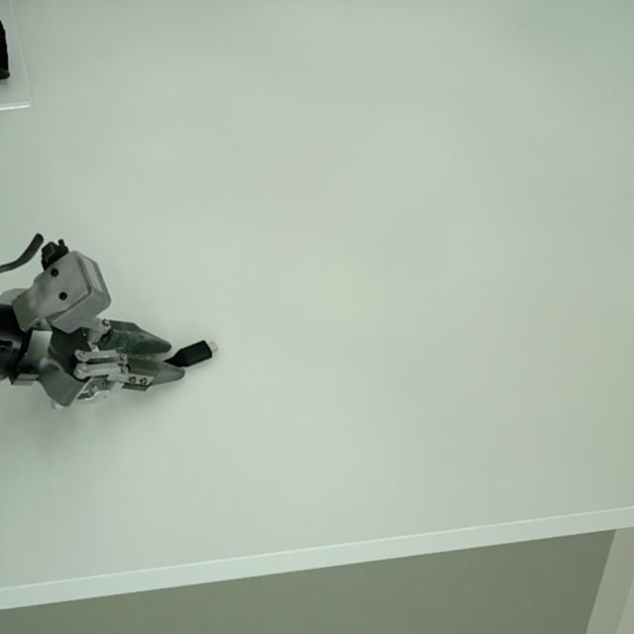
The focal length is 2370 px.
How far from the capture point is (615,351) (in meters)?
1.768

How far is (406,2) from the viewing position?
6.547ft

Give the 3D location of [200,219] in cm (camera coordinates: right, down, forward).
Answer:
(-9.0, -7.5, 182.4)

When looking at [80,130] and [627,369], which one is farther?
[80,130]

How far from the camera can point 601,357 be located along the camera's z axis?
1.764 metres

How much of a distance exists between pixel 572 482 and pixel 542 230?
241mm

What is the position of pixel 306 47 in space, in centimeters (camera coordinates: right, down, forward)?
(-0.9, -22.3, 195.3)

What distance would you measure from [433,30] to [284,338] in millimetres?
359

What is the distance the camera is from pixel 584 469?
5.566ft

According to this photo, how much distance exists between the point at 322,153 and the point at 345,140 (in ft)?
0.078

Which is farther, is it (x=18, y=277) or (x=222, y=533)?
(x=18, y=277)

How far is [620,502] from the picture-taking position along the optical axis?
66.12 inches

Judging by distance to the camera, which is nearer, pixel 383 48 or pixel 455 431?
pixel 455 431

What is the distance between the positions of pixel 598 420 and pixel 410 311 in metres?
0.166

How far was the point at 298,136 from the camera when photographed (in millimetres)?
1888

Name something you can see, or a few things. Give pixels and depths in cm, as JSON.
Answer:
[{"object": "small black plug", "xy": [181, 360], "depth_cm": 172.4}]

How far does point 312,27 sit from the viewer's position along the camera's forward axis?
1.969 meters

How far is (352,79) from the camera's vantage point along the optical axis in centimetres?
193.2
